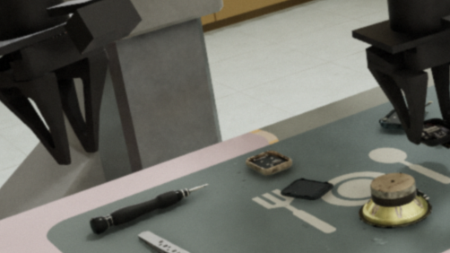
[request] will need to grip the round gold component, how wide is it
(Unit: inches) Round it. Answer in a sentence.
[reply] The span of the round gold component from edge to edge is 2 inches.
[request] Judging from the image, how far is the curved metal tweezers seen at <152, 241> from the black precision screwdriver seen at <168, 198> (inches)? Round it. Answer in a sentence.
[reply] The real-world distance between the curved metal tweezers seen at <152, 241> and the black precision screwdriver seen at <168, 198> is approximately 3 inches.
[request] What is the distance between the camera and the round gold component (inches)? Round it. Answer in a sentence.
[reply] The round gold component lies at roughly 32 inches from the camera.
